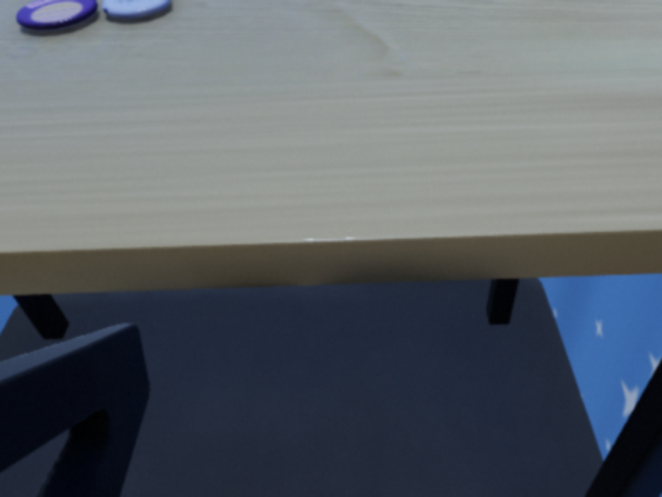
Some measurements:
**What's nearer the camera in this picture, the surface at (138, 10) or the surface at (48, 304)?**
the surface at (138, 10)

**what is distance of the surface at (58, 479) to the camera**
about 82 millimetres

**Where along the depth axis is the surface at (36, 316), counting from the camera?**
about 1108 millimetres

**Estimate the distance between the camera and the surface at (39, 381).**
about 69 millimetres

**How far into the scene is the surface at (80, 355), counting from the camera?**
about 78 millimetres

